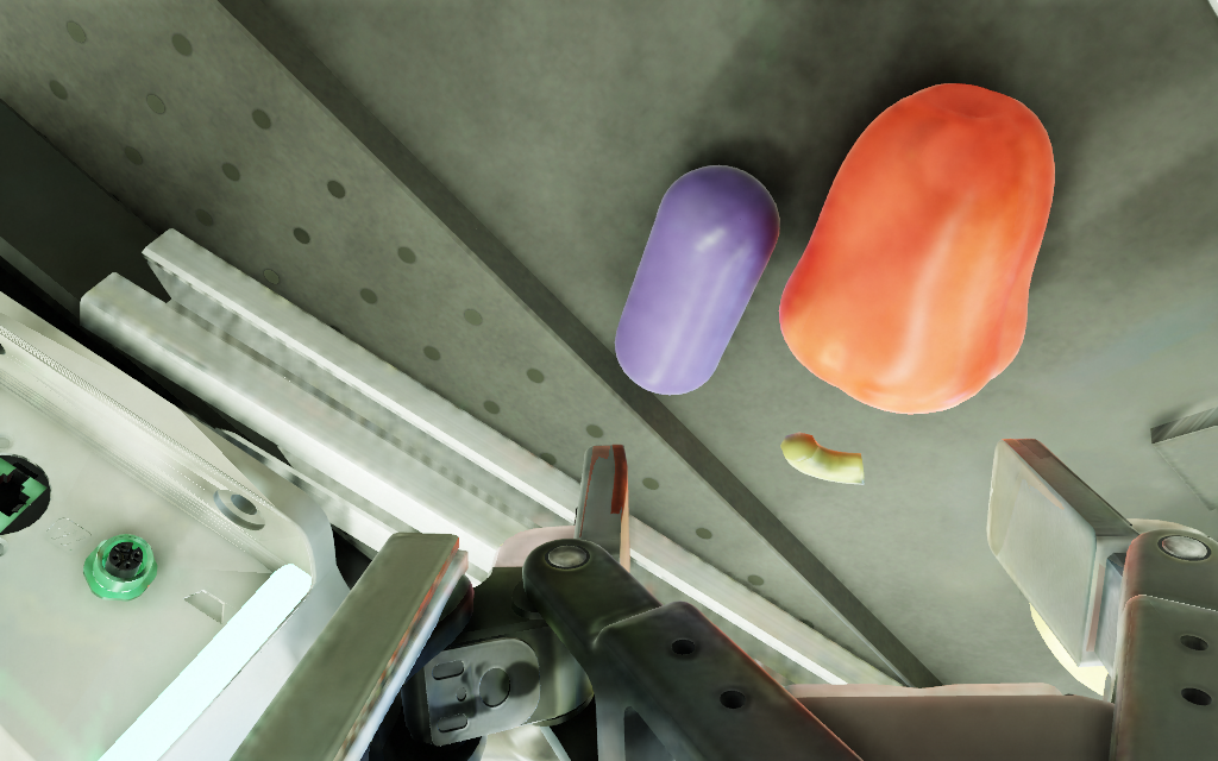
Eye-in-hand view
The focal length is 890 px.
**Question:** The red pepper toy at (x=956, y=256) — depth?
**Answer:** 0.17 meters

**Question:** Compared to 0.02 meters, is the red pepper toy at (x=956, y=256) wider? Return a boolean.
**Answer:** true

**Question:** How wide is the purple eggplant toy at (x=667, y=324) where the fingers would close on it?
**Answer:** 0.03 meters

**Question:** How far away does the purple eggplant toy at (x=667, y=324) sit from the point where this was shot?
**Answer:** 0.22 meters

**Question:** what's the real distance the purple eggplant toy at (x=667, y=324) to the red pepper toy at (x=956, y=256)
**Answer:** 0.07 meters

